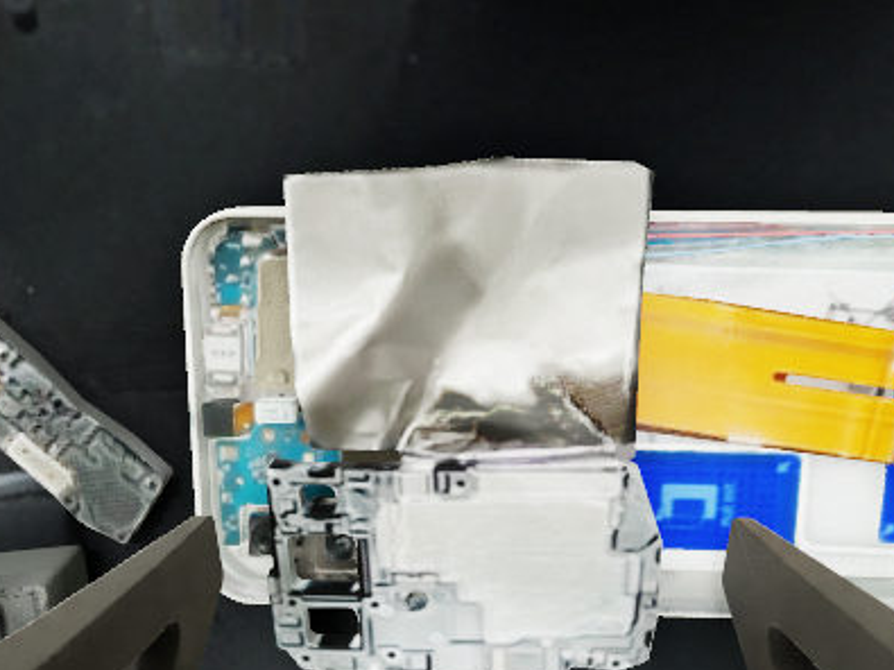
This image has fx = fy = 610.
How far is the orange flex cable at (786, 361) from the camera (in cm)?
11.1
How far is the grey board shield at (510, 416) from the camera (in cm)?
10.6
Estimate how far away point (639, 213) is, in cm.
10.1
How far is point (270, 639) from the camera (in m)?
0.129
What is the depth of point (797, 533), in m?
0.114
